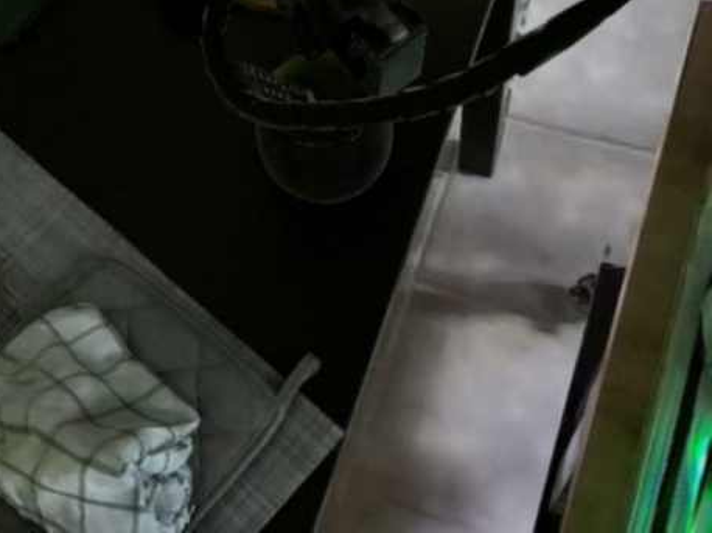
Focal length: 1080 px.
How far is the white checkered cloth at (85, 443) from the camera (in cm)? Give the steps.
Physical span ≈ 13.6 cm
Edge pixels: (18, 509), (157, 374)
Span in the image = √((157 - 18)² + (509 - 374)²) = 194 px
Distance = focal length · physical span / span in the image = 1080 · 13.6 / 194 = 75.7 cm
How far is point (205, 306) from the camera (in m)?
0.84
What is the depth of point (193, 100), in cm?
93.3
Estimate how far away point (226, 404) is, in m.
0.79
